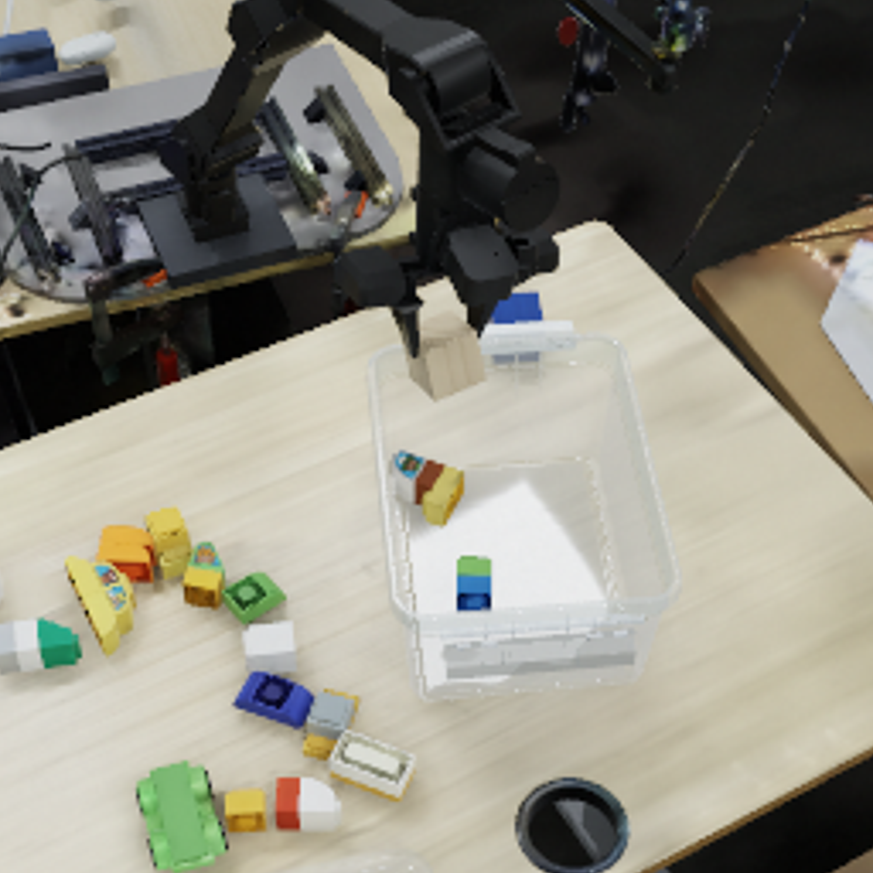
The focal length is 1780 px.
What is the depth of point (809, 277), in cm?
207.6
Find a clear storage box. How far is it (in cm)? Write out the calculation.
Pixel: (612, 554)
Edges: (382, 523), (661, 494)
Apparent size = sqrt((661 - 382)^2 + (523 - 494)^2) = 281 px
Real size ≈ 24.0 cm
Depth = focal length * real size / apparent size = 1780 * 24.0 / 281 = 152.0 cm
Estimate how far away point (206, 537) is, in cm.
166.0
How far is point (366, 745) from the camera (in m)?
1.495
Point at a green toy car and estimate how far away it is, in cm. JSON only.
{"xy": [179, 826], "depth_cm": 143.4}
